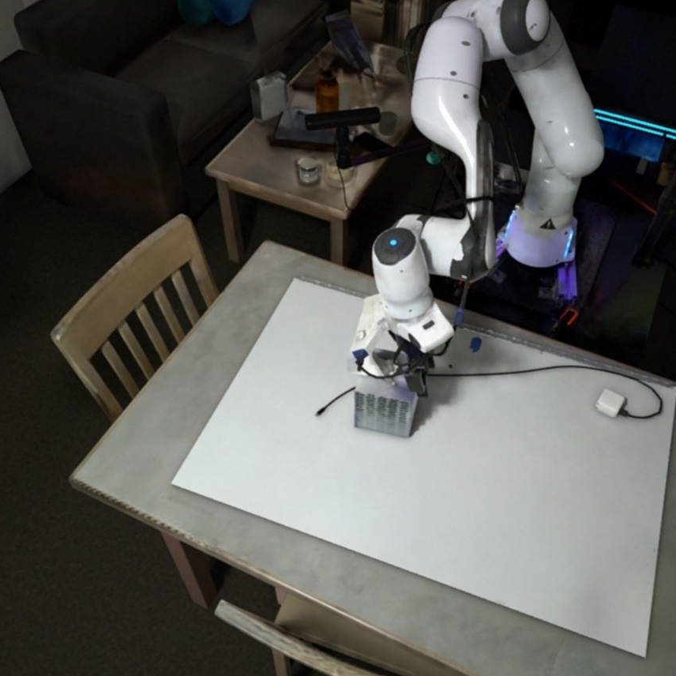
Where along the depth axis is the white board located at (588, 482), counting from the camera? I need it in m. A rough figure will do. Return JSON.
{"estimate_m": 1.4}
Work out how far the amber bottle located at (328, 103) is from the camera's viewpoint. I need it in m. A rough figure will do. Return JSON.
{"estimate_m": 2.5}
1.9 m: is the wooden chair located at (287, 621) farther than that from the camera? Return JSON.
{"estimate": false}
